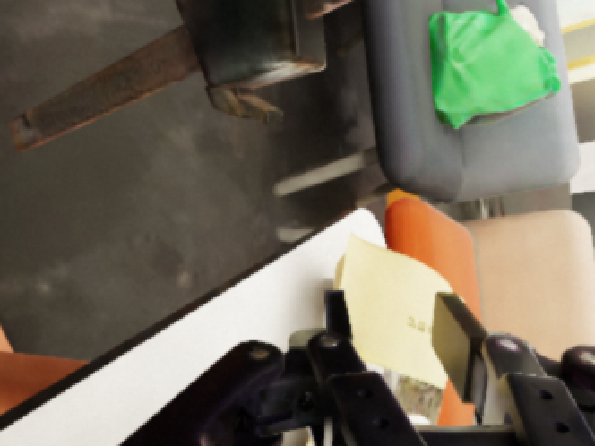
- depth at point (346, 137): 1.869 metres
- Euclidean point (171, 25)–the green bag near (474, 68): 0.822 metres
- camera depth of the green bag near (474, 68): 1.281 metres
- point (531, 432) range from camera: 0.079 metres
